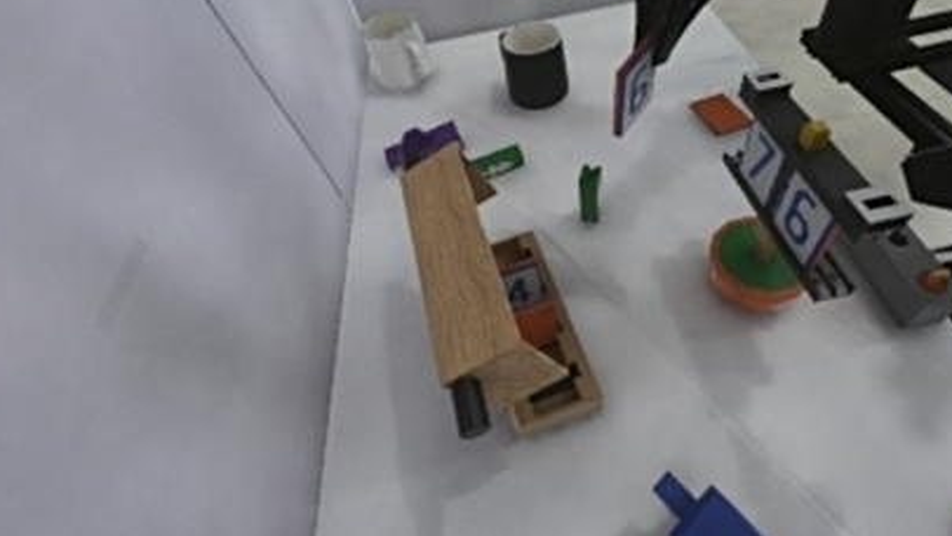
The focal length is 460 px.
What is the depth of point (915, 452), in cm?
35.5
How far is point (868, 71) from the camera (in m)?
0.632
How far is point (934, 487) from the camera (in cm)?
33.9
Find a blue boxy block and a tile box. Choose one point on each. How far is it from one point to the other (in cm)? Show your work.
Blue boxy block: at (722, 534), depth ≈ 27.1 cm
Tile box: at (518, 386), depth ≈ 30.8 cm
Difference in the image plane ≈ 14.2 cm
Depth difference = 30.8 − 27.1 = 3.7 cm
Straight-line distance = √(difference in the image plane² + depth difference²) = √(14.2² + 3.7²) = 14.7 cm
